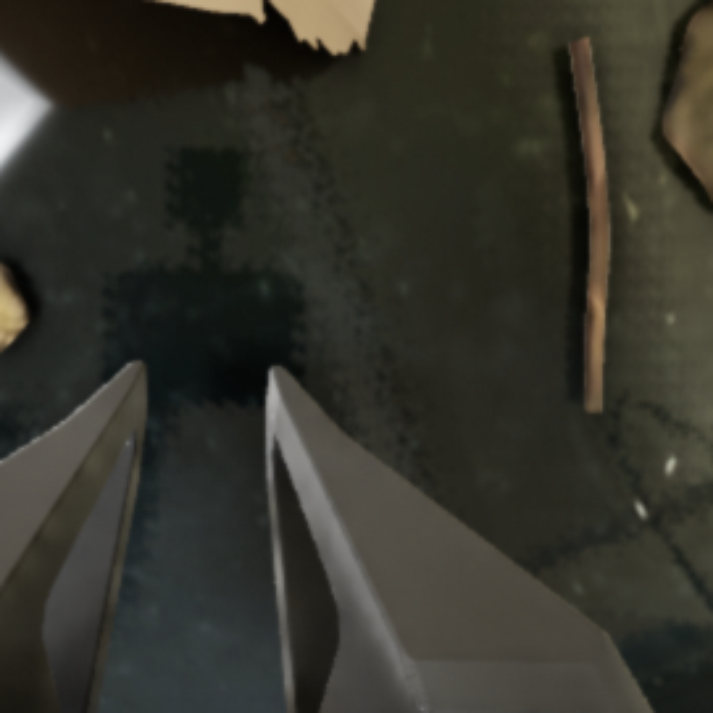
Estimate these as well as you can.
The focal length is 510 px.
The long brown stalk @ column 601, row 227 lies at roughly 16 centimeters from the camera.
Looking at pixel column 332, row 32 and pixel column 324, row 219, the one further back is pixel column 324, row 219.
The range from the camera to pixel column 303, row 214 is 14 centimeters.
